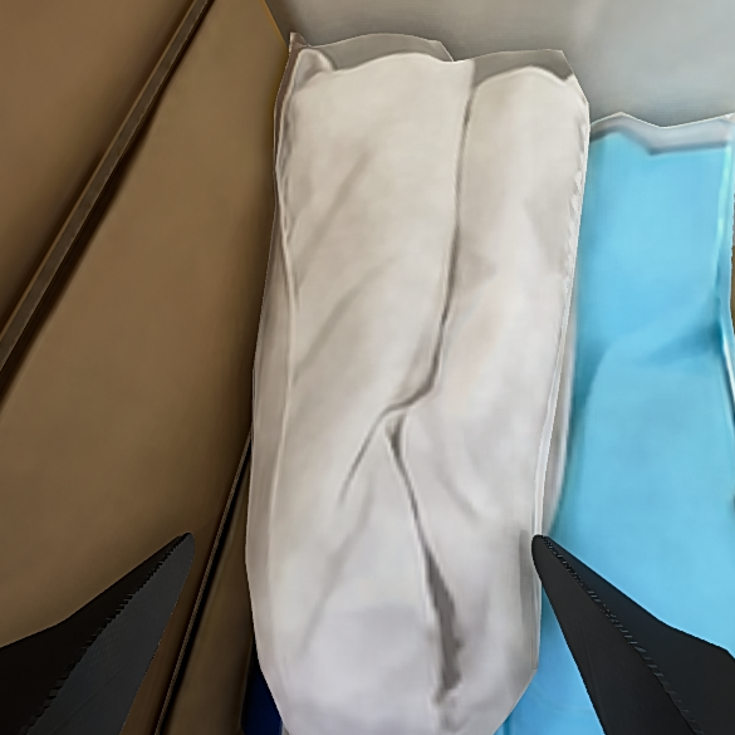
The range from the camera to pixel x=94, y=328 is 9.2 cm.
Seen from the camera, the rolled white shirt at x=434, y=601 lies at a depth of 8.6 cm.
In this image, the depth of pixel x=184, y=73 is roughly 11.1 cm.
The camera sees pixel x=253, y=223 at a depth of 13.8 cm.
Of pixel x=338, y=81 and pixel x=419, y=563, the one nearer the lens is pixel x=419, y=563.
From the viewpoint of this photo, pixel x=337, y=107 is 14.0 cm away.
